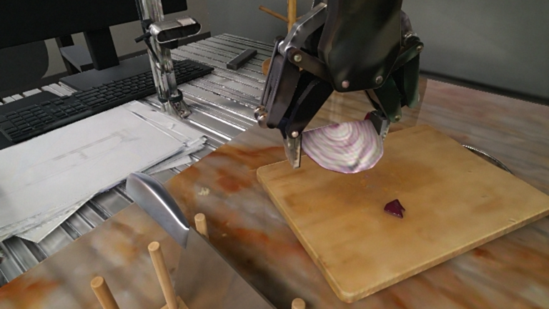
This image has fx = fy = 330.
Tell me the distance from the viewpoint to the keyboard at (37, 121).
[A] 607 millimetres
[B] 914 millimetres
[C] 403 millimetres
[D] 268 millimetres
[A]
Tell me the distance from the viewpoint to the red onion at (334, 141).
[A] 144 millimetres
[B] 101 millimetres
[C] 206 millimetres
[D] 295 millimetres
[D]
Tell me the distance from the viewpoint to the spot at pixel (204, 153).
[A] 553 millimetres
[B] 388 millimetres
[A]
Tell me the distance from the viewpoint to the spot at pixel (515, 162).
[A] 262 millimetres
[B] 66 millimetres
[C] 131 millimetres
[D] 525 millimetres
[D]
Tell me the distance from the viewpoint to the white paper sheets at (38, 216).
[A] 1944 millimetres
[B] 894 millimetres
[C] 411 millimetres
[C]
